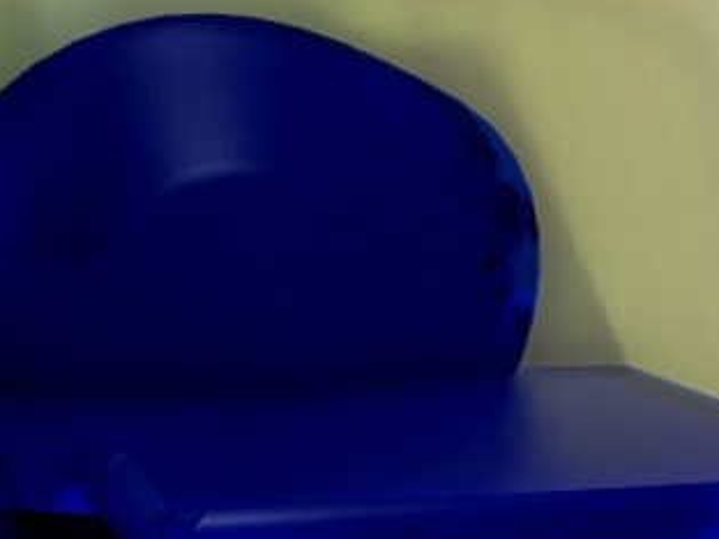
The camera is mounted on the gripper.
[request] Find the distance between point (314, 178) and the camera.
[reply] Approximately 17.7 centimetres.
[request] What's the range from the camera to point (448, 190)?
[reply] Approximately 19.1 centimetres.
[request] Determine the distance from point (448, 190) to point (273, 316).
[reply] Approximately 4.7 centimetres.
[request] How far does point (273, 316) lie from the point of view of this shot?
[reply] Approximately 17.4 centimetres.
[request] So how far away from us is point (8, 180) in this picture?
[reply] Approximately 17.2 centimetres.
